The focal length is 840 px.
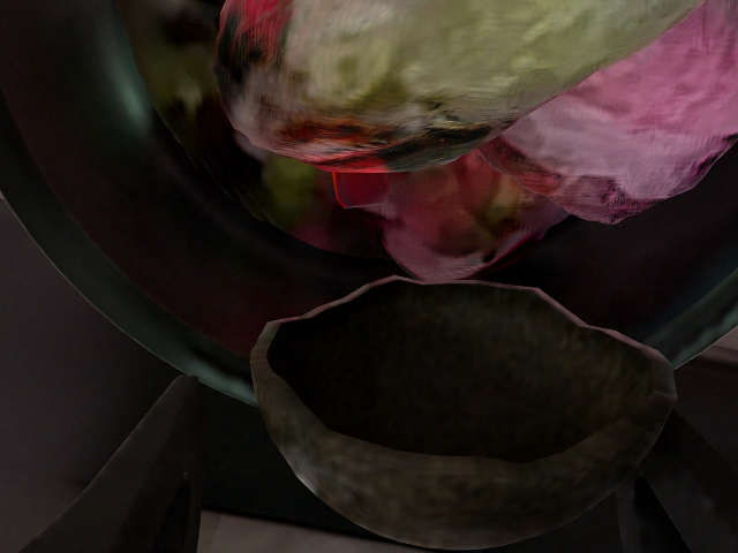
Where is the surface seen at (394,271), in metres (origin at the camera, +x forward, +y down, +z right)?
(0.333, -0.002, 0.010)

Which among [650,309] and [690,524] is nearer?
[690,524]

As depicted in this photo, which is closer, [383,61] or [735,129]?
[383,61]

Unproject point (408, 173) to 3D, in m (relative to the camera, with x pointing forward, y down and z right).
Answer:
(0.289, -0.035, 0.014)

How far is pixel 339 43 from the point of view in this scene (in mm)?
170

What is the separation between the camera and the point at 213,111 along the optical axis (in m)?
0.29

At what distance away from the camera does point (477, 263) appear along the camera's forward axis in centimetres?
31.1

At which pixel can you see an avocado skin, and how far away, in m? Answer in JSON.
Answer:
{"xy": [487, 421], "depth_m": 0.150}

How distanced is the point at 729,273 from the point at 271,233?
0.568 feet

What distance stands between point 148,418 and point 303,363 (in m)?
0.04

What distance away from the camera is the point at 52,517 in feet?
0.65

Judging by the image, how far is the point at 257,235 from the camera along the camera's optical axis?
0.32m

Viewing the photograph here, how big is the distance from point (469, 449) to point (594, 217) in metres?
0.14

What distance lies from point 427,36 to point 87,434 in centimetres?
14.0

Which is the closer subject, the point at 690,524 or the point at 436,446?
the point at 690,524

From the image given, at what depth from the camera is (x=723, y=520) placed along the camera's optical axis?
9.7cm

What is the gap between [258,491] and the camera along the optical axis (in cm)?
22.1

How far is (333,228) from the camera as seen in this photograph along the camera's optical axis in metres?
0.31
